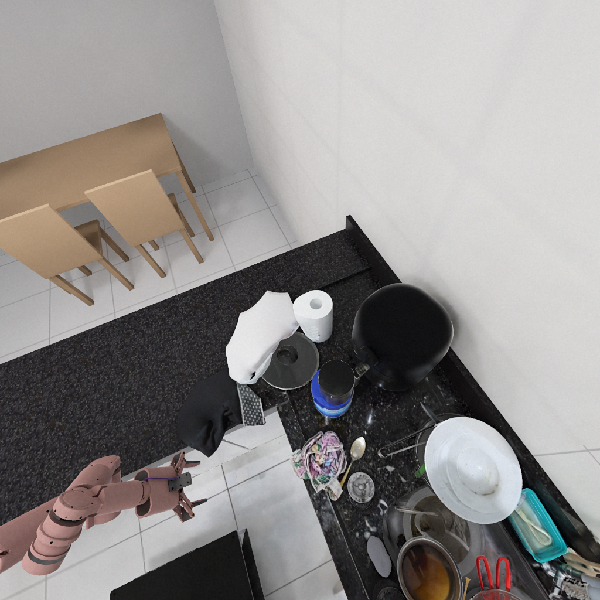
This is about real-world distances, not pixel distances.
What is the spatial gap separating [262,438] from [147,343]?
773 mm

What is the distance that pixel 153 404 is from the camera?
1050 millimetres

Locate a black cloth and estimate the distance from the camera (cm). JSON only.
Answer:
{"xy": [213, 418], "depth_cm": 99.5}

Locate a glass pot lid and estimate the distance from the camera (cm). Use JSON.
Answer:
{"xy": [302, 354], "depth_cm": 107.5}

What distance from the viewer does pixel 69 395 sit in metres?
1.09

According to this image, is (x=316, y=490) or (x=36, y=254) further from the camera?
(x=36, y=254)

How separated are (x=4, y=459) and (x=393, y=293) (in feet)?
4.50

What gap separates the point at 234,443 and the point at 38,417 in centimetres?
74.0

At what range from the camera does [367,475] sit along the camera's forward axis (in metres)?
0.89

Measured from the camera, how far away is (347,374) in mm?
779

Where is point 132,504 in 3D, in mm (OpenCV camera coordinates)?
(-324, 395, 583)

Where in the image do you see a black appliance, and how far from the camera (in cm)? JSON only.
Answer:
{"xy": [401, 341], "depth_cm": 78.3}

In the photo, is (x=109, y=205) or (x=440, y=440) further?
(x=109, y=205)

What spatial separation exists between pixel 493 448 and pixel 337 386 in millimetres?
502

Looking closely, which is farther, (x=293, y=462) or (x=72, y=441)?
(x=72, y=441)

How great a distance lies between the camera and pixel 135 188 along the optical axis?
1828 mm

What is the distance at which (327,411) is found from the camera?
0.92m

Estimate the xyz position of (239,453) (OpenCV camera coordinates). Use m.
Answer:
(-0.321, 0.822, 1.609)

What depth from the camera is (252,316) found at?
1111 mm

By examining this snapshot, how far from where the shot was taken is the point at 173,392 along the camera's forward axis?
1065 mm
